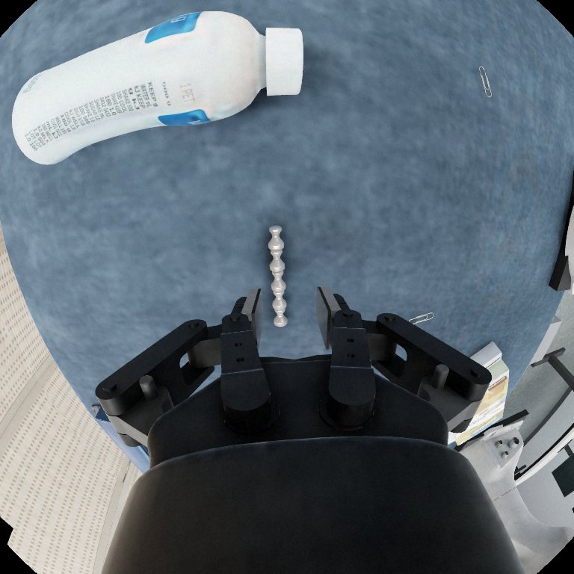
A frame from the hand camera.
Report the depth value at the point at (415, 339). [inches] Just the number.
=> 3.6
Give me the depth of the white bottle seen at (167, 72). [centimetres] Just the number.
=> 7.7
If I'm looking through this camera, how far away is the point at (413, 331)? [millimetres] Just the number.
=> 98
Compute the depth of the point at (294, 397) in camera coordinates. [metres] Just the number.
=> 0.070
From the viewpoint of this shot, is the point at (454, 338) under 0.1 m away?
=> No
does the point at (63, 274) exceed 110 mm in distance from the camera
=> Yes
